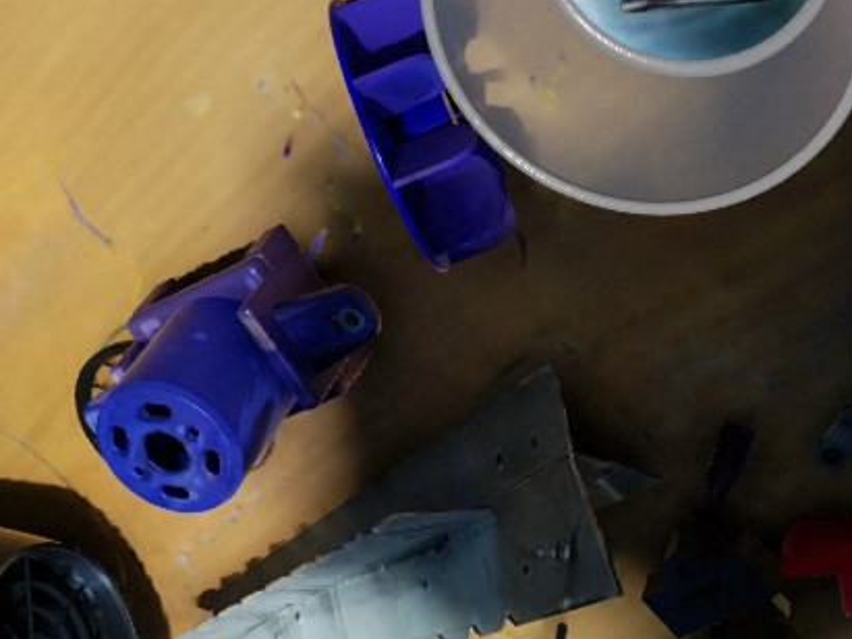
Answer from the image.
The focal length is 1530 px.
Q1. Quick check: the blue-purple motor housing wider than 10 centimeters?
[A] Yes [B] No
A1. B

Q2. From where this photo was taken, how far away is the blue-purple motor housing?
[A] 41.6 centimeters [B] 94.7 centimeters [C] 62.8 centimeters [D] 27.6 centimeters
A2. D

